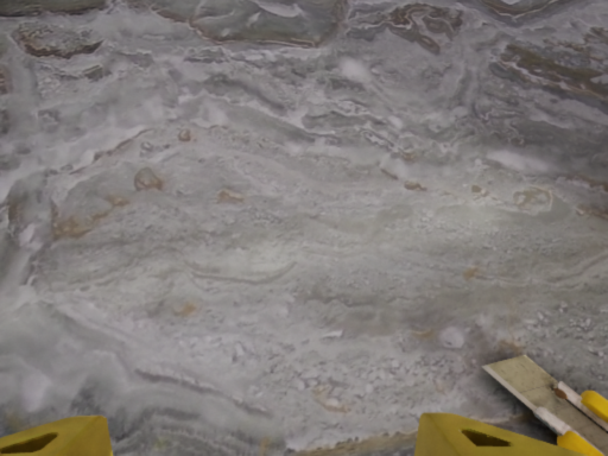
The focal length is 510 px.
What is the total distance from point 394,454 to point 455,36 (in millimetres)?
259

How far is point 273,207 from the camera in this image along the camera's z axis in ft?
0.840

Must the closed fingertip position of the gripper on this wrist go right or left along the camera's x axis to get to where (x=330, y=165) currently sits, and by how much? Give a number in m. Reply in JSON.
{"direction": "right", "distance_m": 0.021}

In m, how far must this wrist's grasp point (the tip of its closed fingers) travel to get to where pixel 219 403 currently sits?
0.126

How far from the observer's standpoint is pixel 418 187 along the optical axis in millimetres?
268

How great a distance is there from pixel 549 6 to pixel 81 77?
0.313 m

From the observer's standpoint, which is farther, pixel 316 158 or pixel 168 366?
pixel 316 158

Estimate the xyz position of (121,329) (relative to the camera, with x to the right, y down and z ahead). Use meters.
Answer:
(-0.079, 0.044, 0.220)

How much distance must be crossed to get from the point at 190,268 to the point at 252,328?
0.135 ft

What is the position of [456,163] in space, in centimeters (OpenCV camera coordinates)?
(8.4, -3.5, 27.7)

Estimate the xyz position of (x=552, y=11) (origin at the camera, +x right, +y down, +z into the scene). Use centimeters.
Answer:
(17.2, -15.0, 35.1)

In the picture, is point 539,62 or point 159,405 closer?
point 159,405

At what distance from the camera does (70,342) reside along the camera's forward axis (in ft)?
0.707

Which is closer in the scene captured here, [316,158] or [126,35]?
[316,158]

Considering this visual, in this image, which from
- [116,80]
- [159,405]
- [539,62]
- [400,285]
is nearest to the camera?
[159,405]

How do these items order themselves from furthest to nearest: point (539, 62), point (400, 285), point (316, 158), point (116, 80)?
point (539, 62) → point (116, 80) → point (316, 158) → point (400, 285)

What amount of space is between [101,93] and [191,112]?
53mm

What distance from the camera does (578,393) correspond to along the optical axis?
21.7 centimetres

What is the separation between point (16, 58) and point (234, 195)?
16.2 centimetres

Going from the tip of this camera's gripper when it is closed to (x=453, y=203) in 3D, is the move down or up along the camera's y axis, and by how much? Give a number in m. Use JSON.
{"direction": "up", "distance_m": 0.050}

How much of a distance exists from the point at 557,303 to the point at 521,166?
80 millimetres

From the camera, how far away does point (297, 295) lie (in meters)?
0.233

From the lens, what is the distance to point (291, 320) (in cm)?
22.6

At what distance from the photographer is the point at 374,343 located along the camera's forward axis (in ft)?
0.732

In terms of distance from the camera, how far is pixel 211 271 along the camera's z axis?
23.6cm

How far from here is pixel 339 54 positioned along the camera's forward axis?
1.037ft

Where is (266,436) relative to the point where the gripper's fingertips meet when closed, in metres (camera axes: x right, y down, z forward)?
(-0.009, 0.046, 0.112)
